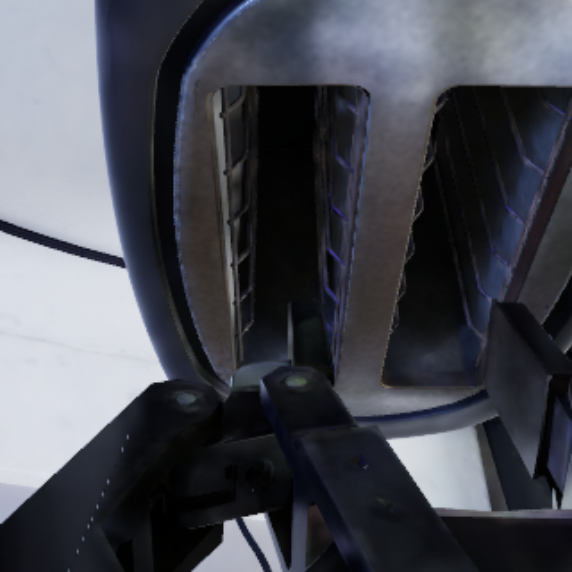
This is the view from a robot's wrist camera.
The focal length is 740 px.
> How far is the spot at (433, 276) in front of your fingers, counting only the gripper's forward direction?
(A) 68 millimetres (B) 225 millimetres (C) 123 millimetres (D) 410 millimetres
C
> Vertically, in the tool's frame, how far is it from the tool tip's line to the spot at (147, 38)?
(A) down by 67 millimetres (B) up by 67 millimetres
B
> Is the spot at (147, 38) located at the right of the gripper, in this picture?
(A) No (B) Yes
A
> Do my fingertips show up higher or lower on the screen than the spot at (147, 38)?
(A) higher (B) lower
B
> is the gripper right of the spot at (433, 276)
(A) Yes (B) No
B
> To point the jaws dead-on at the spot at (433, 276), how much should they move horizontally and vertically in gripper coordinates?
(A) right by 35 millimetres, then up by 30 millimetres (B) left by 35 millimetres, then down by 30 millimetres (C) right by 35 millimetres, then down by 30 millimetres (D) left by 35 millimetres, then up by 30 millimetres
C
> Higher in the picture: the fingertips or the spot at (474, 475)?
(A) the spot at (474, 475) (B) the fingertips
B
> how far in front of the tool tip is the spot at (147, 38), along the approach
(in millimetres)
7 millimetres
